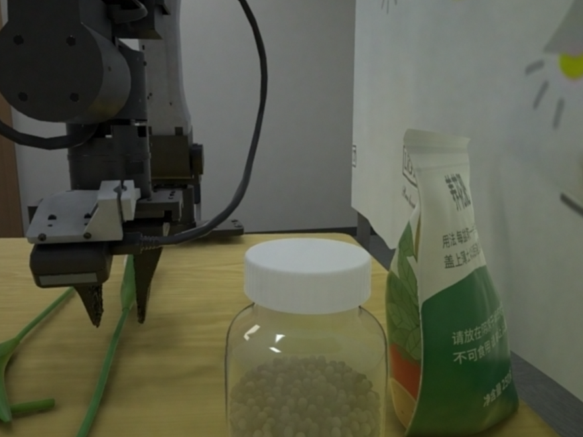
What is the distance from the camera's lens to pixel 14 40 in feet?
0.740

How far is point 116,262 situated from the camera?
21.91 inches

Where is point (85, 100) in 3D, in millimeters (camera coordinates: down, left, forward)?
(-62, 108, 234)

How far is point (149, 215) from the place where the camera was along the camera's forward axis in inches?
12.66

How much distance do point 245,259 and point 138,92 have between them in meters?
0.203

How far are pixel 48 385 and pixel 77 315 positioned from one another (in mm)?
114

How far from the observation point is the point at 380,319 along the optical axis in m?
0.405

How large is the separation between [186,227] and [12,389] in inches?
14.04

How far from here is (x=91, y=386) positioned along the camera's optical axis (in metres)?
0.295

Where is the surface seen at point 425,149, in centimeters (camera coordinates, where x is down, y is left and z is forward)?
(-3.1, -6.1, 21.0)

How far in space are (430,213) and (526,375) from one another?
1820mm

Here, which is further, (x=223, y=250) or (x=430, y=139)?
(x=223, y=250)

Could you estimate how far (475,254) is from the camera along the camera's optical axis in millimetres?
244

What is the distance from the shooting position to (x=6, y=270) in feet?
1.717

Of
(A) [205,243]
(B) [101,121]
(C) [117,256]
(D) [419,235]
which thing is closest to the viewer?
(D) [419,235]

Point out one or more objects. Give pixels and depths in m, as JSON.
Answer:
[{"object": "pink tulip", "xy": [128, 286], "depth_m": 0.422}]

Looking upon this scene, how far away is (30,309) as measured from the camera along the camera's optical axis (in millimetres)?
414

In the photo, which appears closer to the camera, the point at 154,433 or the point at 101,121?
the point at 154,433
